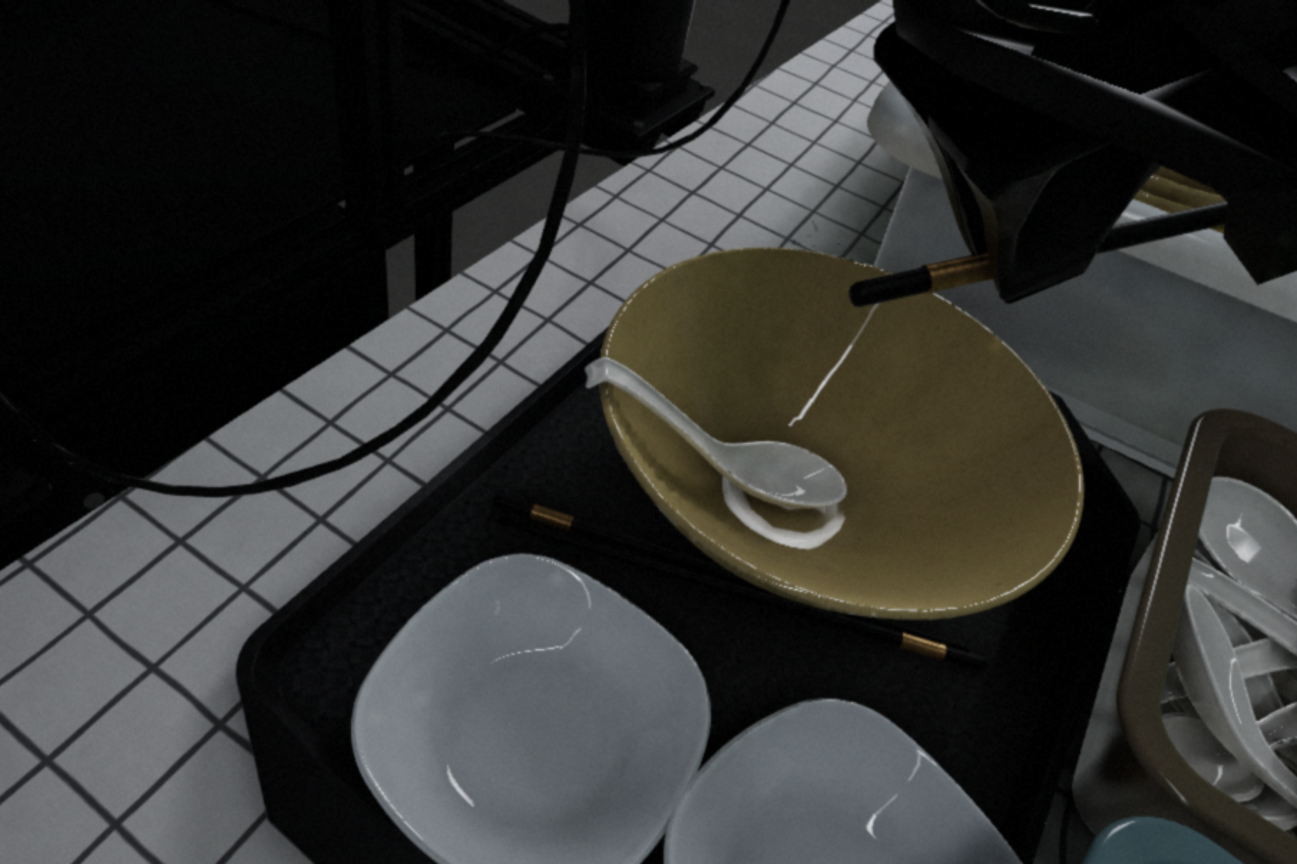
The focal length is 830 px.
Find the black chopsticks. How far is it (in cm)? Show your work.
Position in the image: (810, 612)
Endpoints: (498, 521), (987, 665)
Span in the image = √((987 - 498)² + (665 - 521)²) = 510 px
Real span ≈ 23.5 cm
Depth = focal length · real span / span in the image = 830 · 23.5 / 510 = 38.2 cm
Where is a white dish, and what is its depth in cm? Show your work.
Position in the image: (576, 705)
Endpoints: (400, 632), (666, 831)
Span in the image = √((666 - 400)² + (831 - 632)²) = 332 px
Real span ≈ 12.4 cm
Depth = focal length · real span / span in the image = 830 · 12.4 / 332 = 31.0 cm
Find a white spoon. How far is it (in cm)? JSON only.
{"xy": [800, 473], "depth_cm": 42.9}
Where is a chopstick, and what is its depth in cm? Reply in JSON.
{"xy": [675, 556], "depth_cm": 39.5}
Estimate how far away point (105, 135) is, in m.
0.63
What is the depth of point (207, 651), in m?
0.34
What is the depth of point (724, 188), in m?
0.62
